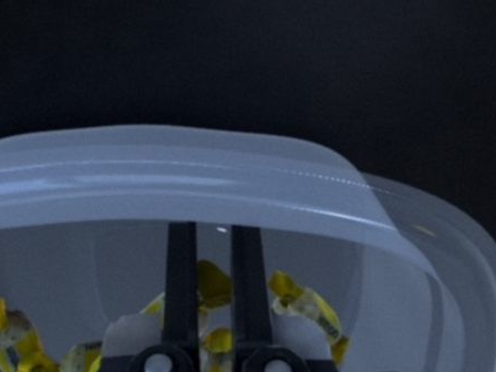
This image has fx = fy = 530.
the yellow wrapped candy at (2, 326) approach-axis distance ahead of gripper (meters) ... 0.016
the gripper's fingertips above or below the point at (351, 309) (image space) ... above
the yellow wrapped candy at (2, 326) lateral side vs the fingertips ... left
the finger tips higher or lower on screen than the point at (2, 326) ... higher
